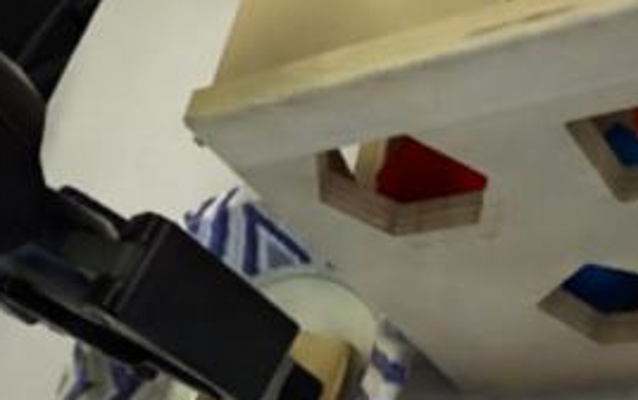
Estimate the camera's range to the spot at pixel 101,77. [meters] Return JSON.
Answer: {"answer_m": 0.588}
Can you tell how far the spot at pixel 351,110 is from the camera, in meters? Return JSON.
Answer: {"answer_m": 0.217}
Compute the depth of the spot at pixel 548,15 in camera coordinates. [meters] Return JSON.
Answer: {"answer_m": 0.186}
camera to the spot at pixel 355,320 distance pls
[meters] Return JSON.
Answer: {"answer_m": 0.366}
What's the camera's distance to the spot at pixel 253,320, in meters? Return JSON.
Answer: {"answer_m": 0.267}
